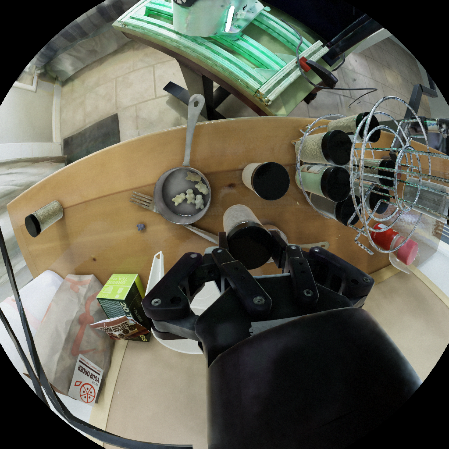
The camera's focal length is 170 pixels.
sideways offset the silver fork near (154, 208) vs gripper Answer: 14 centimetres to the left
How far ahead of the fingertips is the silver fork near (154, 208), measured along the gripper's pointing direction? Answer: 12 centimetres
